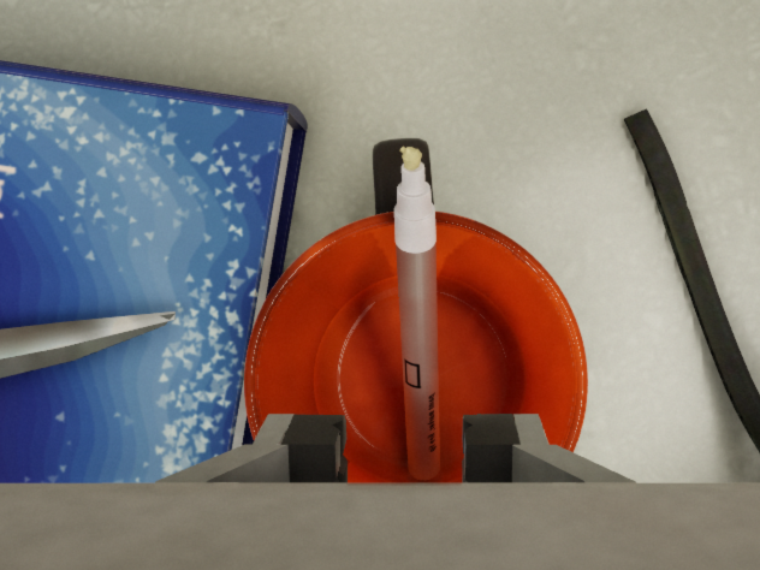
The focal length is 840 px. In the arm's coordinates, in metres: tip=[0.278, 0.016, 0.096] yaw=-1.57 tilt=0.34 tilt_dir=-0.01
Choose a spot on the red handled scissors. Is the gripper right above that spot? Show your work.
Red handled scissors: pixel (31, 351)
Where the gripper would land: (415, 421)
Error right in the picture ≈ -0.123 m
Error up in the picture ≈ 0.021 m
Picture right, in the arm's axes = (cos(yaw), sin(yaw)) = (cos(-1.57), sin(-1.57)) = (0.001, -1.000)
Picture up, in the arm's axes = (-sin(yaw), cos(yaw)) = (1.000, 0.001)
Move = error right × picture right + error up × picture up = -0.123 × (0.001, -1.000) + 0.021 × (1.000, 0.001) = (0.021, 0.123) m
Target = tip + move = (0.278, 0.016) + (0.021, 0.123) = (0.299, 0.139) m
Length of the move = √(0.021² + 0.123²) = 0.125 m
Lined up (within 0.02 m)? 0.125 ≥ 0.02, so no
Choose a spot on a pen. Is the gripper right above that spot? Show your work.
Pen: pixel (419, 259)
Where the gripper would land: (415, 421)
Error right in the picture ≈ 0.002 m
Error up in the picture ≈ 0.044 m
Picture right, in the arm's axes = (cos(yaw), sin(yaw)) = (cos(-1.57), sin(-1.57)) = (0.001, -1.000)
Picture up, in the arm's axes = (-sin(yaw), cos(yaw)) = (1.000, 0.001)
Move = error right × picture right + error up × picture up = 0.002 × (0.001, -1.000) + 0.044 × (1.000, 0.001) = (0.044, -0.002) m
Target = tip + move = (0.278, 0.016) + (0.044, -0.002) = (0.322, 0.014) m
Length of the move = √(0.044² + (-0.002)²) = 0.044 m
Lined up (within 0.02 m)? 0.044 ≥ 0.02, so no
